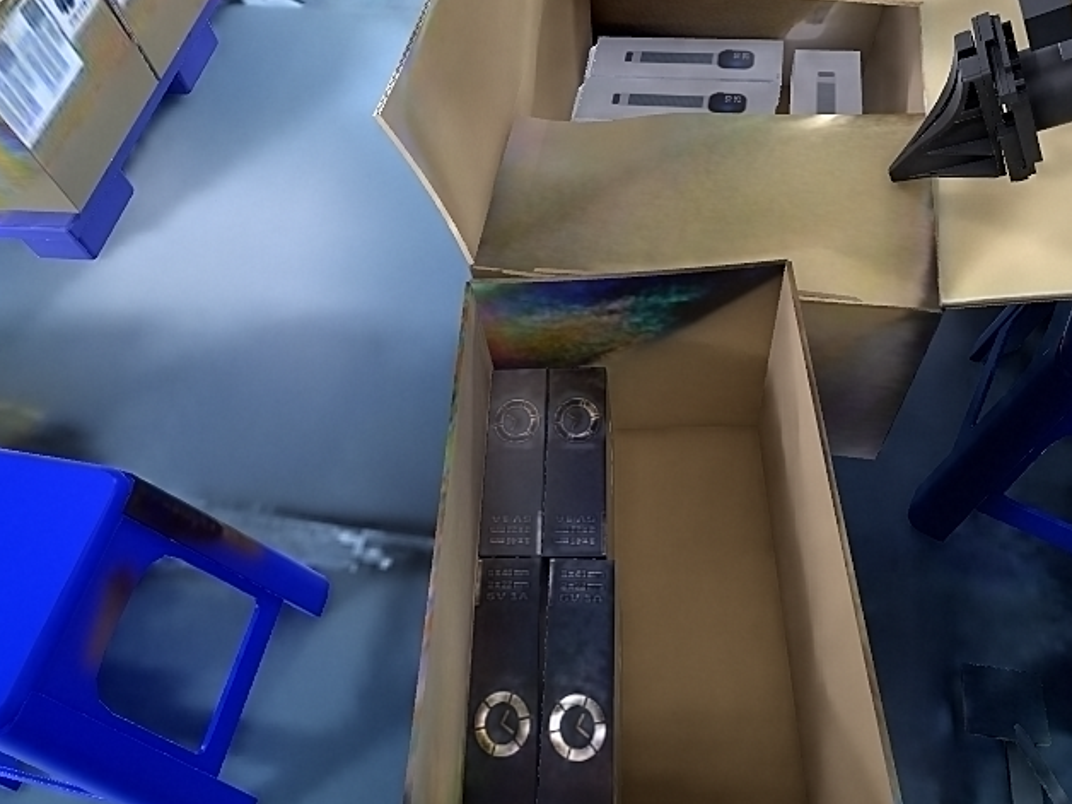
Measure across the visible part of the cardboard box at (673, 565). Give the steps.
True size ≈ 23.5 cm
Endpoints: (431, 565), (853, 565)
Apparent size = 853 - 431 = 422 px
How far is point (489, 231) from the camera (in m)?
0.693
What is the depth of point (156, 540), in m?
0.898
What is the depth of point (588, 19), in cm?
106.9
